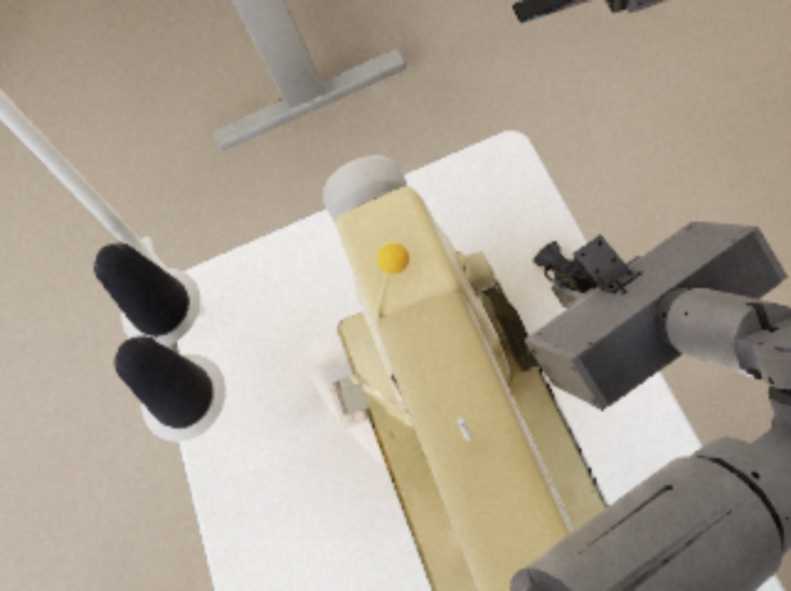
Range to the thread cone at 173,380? 83.9 cm
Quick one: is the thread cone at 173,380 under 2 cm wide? no
